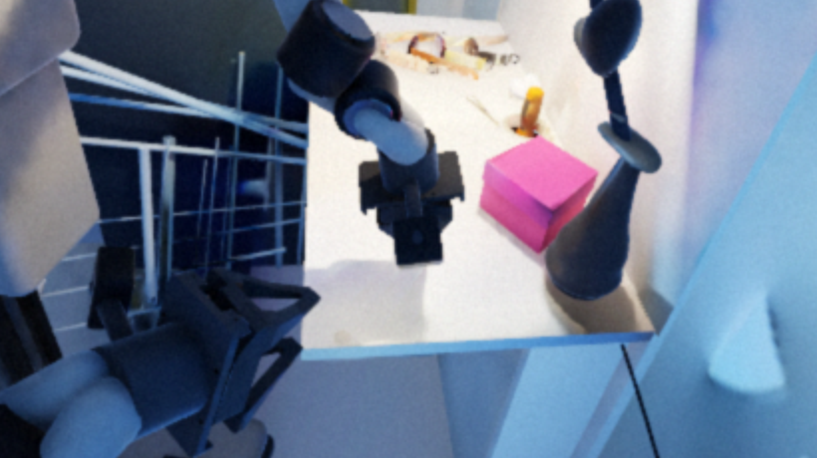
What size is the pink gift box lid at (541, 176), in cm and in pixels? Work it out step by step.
Real size ≈ 10.8 cm
Endpoints: (506, 149), (575, 203)
Apparent size = √((575 − 506)² + (203 − 149)²) = 88 px
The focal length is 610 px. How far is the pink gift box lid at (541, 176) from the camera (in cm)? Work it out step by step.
Distance = focal length × real size / apparent size = 610 × 10.8 / 88 = 74.9 cm
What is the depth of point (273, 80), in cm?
162.4
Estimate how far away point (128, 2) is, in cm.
143.6
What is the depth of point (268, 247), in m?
1.989
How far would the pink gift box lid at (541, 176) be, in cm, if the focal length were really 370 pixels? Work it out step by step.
Distance = focal length × real size / apparent size = 370 × 10.8 / 88 = 45.4 cm
